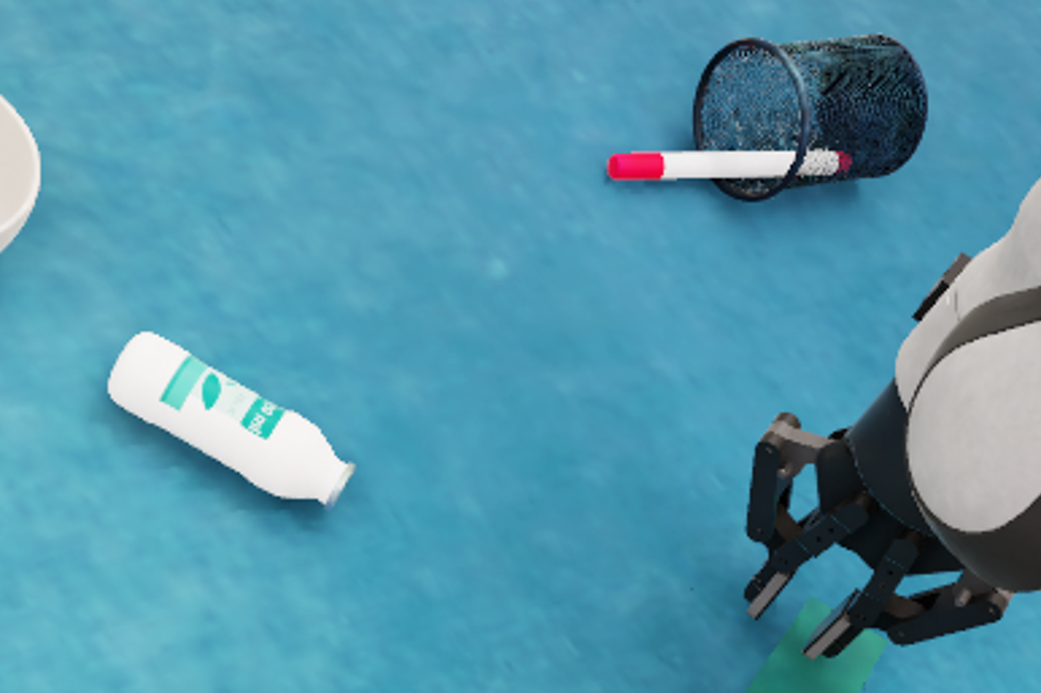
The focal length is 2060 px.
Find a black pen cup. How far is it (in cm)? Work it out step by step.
Position in the image: (864, 76)
Endpoints: (693, 121), (927, 116)
Size in the image = sqrt((927 - 693)**2 + (121 - 116)**2) = 234 px
Physical size ~ 13.0 cm
Distance from the camera = focal length * physical size / size in the image = 2060 * 13.0 / 234 = 114.4 cm
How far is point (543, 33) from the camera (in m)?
1.210
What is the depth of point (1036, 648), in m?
1.054
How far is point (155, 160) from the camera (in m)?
1.062
